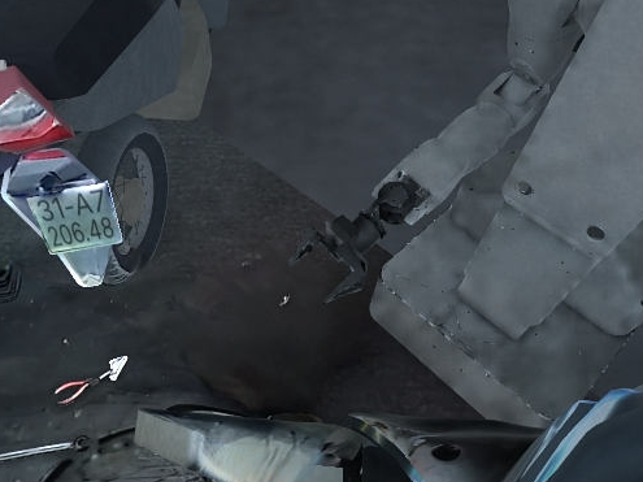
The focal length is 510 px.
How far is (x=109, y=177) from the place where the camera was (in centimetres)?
115.9

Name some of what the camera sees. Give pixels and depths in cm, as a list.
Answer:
- parked motorcycle (78, 53): 86.5 cm
- long silver wrench (66, 447): 121.7 cm

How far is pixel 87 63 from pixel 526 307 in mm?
993

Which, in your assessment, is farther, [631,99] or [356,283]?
[356,283]

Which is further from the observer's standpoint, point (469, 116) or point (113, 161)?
point (113, 161)

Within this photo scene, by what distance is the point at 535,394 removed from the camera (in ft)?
3.778

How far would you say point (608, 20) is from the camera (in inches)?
24.75

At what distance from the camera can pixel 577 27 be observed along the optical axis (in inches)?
34.41

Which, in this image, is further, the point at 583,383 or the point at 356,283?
the point at 583,383

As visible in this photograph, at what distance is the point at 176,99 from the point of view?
1550mm

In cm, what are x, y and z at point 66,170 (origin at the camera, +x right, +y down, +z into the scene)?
(-51.6, -14.2, 98.0)

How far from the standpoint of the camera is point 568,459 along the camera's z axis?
0.313 metres

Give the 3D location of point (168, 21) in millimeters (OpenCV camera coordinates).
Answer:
(-405, -576, 1291)

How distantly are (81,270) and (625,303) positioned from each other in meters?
1.172

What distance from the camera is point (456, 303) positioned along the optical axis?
1.260 meters

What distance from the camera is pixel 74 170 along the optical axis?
985 millimetres

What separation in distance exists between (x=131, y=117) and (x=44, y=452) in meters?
0.867

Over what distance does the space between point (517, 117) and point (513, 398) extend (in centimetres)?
59.1
